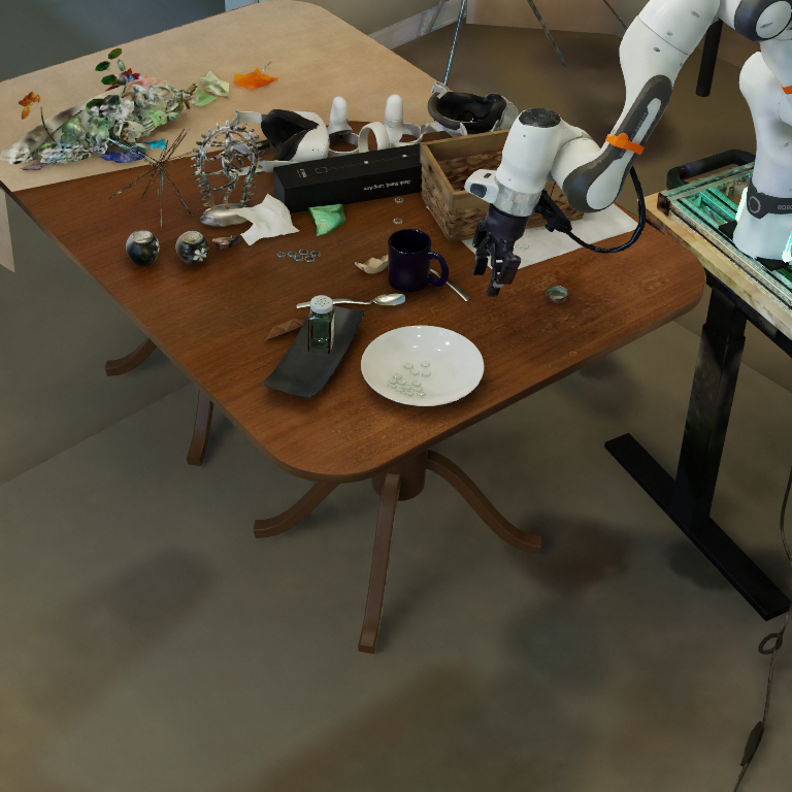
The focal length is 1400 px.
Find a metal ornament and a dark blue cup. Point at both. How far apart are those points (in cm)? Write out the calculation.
Metal ornament: pixel (219, 211), depth ≈ 283.7 cm
Dark blue cup: pixel (416, 273), depth ≈ 265.4 cm
Difference across the image ≈ 42.2 cm
Depth difference = 283.7 - 265.4 = 18.3 cm
Total distance = sqrt(difference across the image^2 + depth difference^2) = sqrt(42.2^2 + 18.3^2) = 46.0 cm
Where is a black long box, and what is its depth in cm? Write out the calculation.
Pixel: (314, 174)
Edge pixels: (344, 155), (352, 202)
Apparent size = sqrt((352 - 344)^2 + (202 - 155)^2) = 48 px
Real size ≈ 10.2 cm
Distance = focal length * real size / apparent size = 1400 * 10.2 / 48 = 297.5 cm
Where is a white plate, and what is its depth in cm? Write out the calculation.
Pixel: (456, 374)
Edge pixels: (360, 366), (483, 366)
Apparent size = 483 - 360 = 123 px
Real size ≈ 21.8 cm
Distance = focal length * real size / apparent size = 1400 * 21.8 / 123 = 248.1 cm
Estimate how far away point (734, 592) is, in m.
3.169
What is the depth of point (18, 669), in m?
2.998
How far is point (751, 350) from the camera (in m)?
3.816
